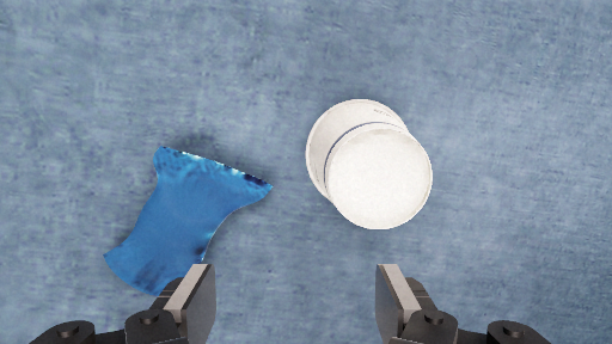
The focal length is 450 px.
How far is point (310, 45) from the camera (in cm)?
29.8
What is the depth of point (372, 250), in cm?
32.4
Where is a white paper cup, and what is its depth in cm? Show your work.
Location: (341, 141)
Endpoints: (331, 200), (406, 129)
Size in pixels = sqrt((406 - 331)^2 + (200 - 129)^2) = 103 px
Actual size: about 5.3 cm
Depth = focal length * actual size / size in pixels = 450 * 5.3 / 103 = 23.2 cm
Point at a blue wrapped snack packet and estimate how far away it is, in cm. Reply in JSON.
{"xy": [190, 201], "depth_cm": 29.3}
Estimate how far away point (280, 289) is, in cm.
33.0
